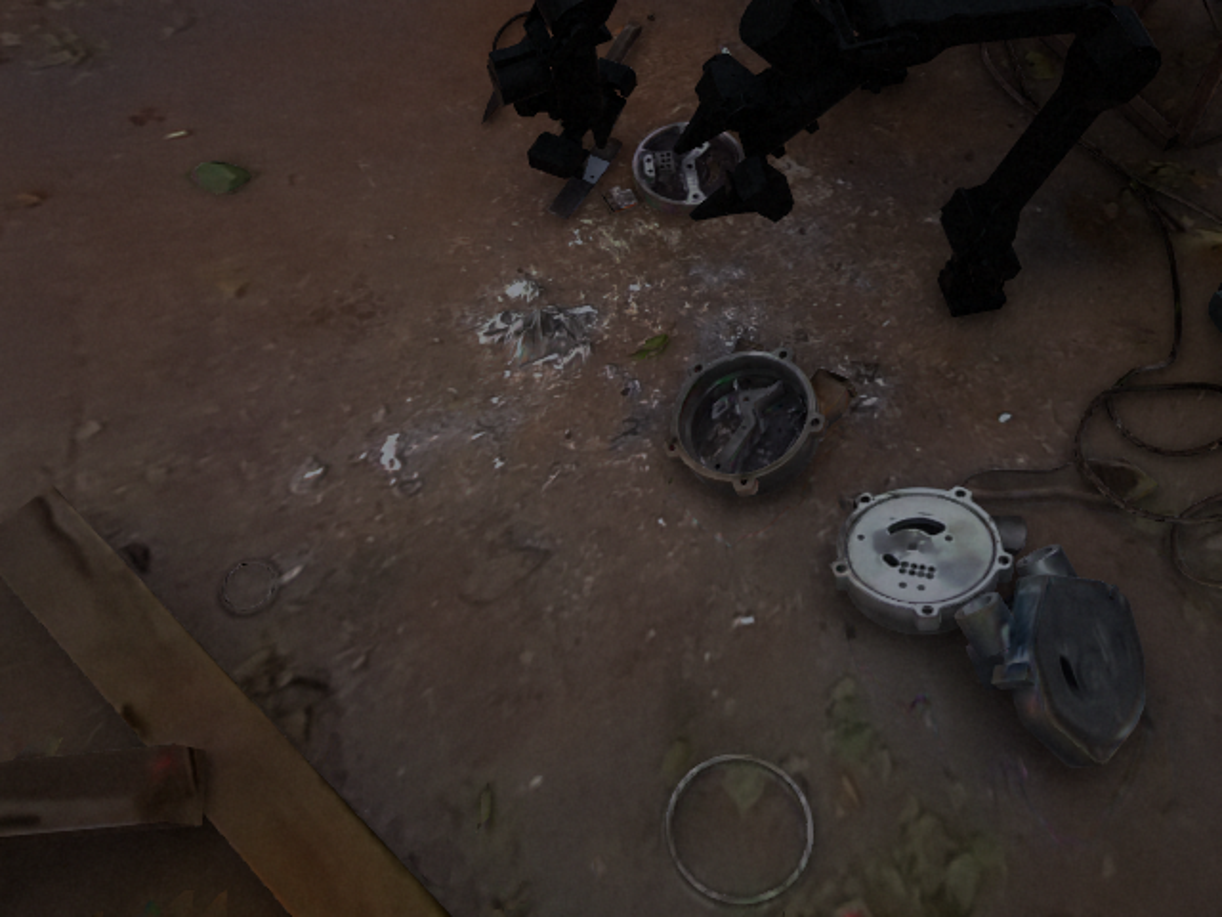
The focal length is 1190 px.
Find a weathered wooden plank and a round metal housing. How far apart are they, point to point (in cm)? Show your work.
Weathered wooden plank: pixel (144, 797), depth: about 108.2 cm
Round metal housing: pixel (726, 423), depth: about 138.8 cm
Offset in the image plane: about 65.8 cm
Depth offset = 138.8 - 108.2 = 30.6 cm
Total distance = sqrt(offset in the image plane^2 + depth offset^2) = sqrt(65.8^2 + 30.6^2) = 72.6 cm
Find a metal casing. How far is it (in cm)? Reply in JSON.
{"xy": [1064, 667], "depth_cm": 113.2}
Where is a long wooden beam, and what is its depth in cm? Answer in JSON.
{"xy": [167, 692], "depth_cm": 119.2}
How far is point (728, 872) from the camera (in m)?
1.151
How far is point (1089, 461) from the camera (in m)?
1.330
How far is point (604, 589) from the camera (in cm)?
130.7
